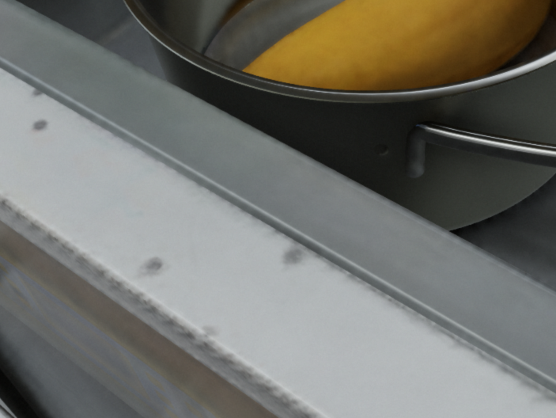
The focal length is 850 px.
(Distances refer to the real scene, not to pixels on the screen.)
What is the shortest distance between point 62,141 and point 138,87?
1.7 cm

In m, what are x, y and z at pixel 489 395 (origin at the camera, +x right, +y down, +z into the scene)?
(0.030, 0.026, 0.120)

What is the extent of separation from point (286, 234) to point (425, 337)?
2.9 cm

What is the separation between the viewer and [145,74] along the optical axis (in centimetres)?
16.7

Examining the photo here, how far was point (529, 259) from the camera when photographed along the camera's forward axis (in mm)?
210

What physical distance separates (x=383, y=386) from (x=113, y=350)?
0.299 ft

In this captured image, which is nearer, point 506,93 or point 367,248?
point 367,248

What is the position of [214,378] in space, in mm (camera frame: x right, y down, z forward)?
(-11, 30, 155)

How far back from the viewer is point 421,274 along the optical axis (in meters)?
0.131

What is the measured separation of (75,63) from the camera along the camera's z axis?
172 mm

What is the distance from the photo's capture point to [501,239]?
0.703 feet

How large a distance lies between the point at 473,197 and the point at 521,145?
0.038 m

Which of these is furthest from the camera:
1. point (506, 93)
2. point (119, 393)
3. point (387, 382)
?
point (119, 393)

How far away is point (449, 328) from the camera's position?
126 millimetres

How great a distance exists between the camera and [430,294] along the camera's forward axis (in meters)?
0.129

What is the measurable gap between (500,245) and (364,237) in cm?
8.7

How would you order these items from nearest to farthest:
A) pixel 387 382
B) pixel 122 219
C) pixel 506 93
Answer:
pixel 387 382
pixel 122 219
pixel 506 93

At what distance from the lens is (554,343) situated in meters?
0.121

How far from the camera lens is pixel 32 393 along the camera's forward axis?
1.344 feet

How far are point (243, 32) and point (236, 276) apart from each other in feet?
0.487

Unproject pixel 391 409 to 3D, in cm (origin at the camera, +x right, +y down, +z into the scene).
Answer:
(1.6, 2.8, 12.1)

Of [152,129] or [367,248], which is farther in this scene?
[152,129]

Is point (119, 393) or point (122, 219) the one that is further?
point (119, 393)
